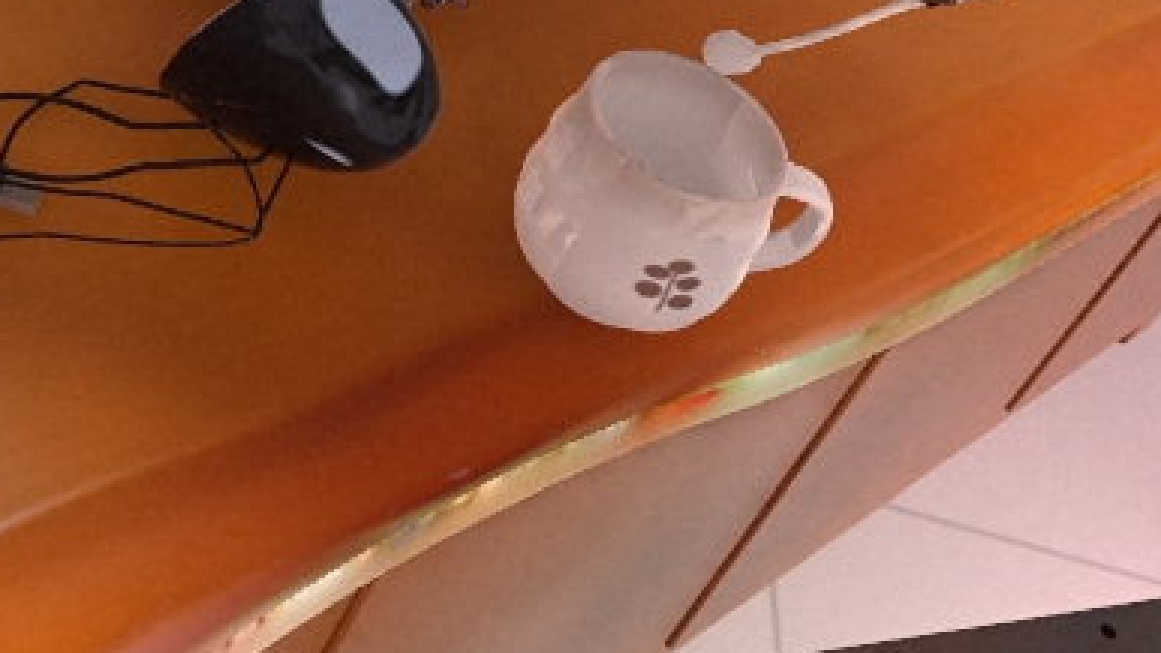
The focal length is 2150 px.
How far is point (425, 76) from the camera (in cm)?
73.3
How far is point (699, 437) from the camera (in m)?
1.036
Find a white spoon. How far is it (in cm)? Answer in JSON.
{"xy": [723, 55], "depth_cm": 74.7}
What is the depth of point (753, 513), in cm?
129.3
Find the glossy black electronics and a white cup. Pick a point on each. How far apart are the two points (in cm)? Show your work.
Glossy black electronics: at (338, 40), depth ≈ 71.0 cm
White cup: at (660, 164), depth ≈ 81.4 cm
Gap across the image ≈ 11.1 cm
Depth gap = 81.4 - 71.0 = 10.4 cm
Straight-line distance = √(gap across the image² + depth gap²) = √(11.1² + 10.4²) = 15.2 cm
